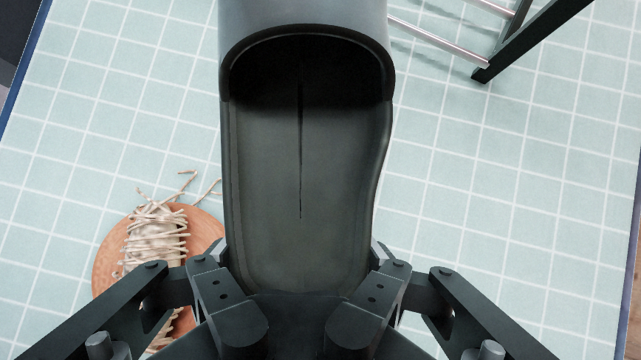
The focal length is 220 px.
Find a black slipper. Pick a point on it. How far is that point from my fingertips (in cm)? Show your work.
Where the fingertips would meet: pixel (299, 245), depth: about 15.3 cm
Black slipper: pixel (305, 21), depth: about 9.2 cm
Forward = object depth - fingertip depth = 9.2 - 15.3 = -6.1 cm
Right of the fingertips: about 0.3 cm
Down from the fingertips: about -10.0 cm
Total distance = sqrt(forward^2 + right^2 + down^2) = sqrt((-6.1)^2 + 0.3^2 + (-10.0)^2) = 11.7 cm
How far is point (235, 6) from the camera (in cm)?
10.9
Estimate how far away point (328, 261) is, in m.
0.133
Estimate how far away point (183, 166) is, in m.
0.246
